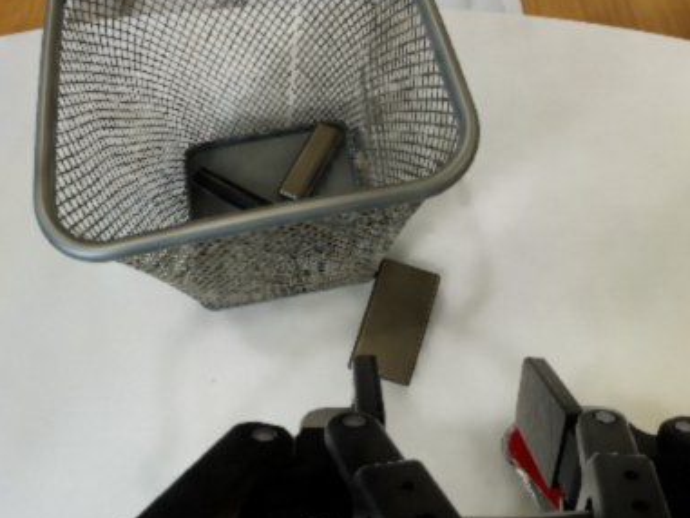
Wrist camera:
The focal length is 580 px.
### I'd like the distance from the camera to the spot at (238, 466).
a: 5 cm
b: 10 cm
b

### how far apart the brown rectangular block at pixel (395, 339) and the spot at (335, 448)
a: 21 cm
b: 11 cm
b

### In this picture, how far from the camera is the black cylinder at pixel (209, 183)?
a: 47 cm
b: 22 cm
b

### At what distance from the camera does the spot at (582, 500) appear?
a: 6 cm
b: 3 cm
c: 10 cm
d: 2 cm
c

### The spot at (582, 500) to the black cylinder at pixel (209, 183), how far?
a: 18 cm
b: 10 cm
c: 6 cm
a

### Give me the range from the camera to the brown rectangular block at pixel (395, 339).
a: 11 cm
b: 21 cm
b

